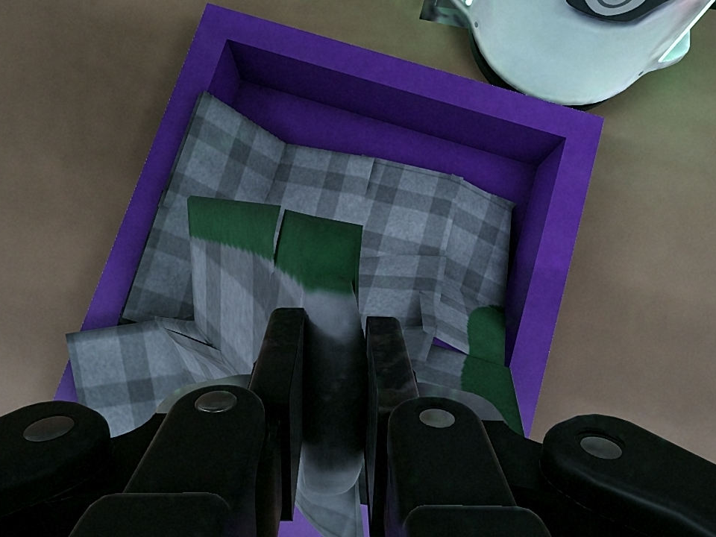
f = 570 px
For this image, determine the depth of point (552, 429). about 6.8 cm
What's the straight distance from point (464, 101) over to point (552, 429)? about 34.7 cm
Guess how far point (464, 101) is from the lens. about 38.5 cm
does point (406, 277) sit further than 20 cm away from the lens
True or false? true
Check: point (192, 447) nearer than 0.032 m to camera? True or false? false
